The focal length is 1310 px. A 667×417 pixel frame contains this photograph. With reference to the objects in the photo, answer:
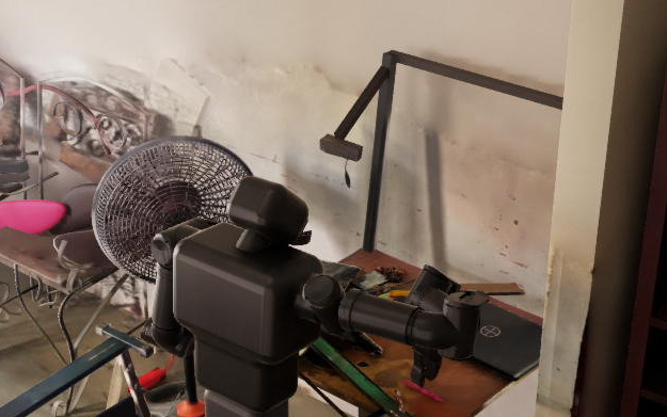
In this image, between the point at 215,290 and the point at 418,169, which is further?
the point at 418,169

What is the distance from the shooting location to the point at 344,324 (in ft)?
9.314

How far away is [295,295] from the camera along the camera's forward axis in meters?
2.884

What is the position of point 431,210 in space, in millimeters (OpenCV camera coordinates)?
(289, 6, 3875)

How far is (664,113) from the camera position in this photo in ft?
9.560

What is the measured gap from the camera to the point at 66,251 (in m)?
4.405

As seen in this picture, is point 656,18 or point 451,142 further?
point 451,142

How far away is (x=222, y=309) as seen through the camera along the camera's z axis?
116.34 inches

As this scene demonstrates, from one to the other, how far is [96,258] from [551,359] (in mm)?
1737

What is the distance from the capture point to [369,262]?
382.7cm

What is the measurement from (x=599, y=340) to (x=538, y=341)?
0.270 m

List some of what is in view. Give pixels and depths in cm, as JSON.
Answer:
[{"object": "dark grey fan", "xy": [176, 208], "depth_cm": 378.2}]

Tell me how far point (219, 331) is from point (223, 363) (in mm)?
101

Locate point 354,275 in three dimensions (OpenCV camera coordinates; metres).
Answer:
(0.060, 0.188, 3.658)

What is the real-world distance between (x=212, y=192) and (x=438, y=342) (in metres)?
1.235

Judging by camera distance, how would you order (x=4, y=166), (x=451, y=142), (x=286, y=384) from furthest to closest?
(x=4, y=166) > (x=451, y=142) > (x=286, y=384)

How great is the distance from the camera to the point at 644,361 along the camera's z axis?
125.71 inches

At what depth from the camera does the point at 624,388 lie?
3.257 metres
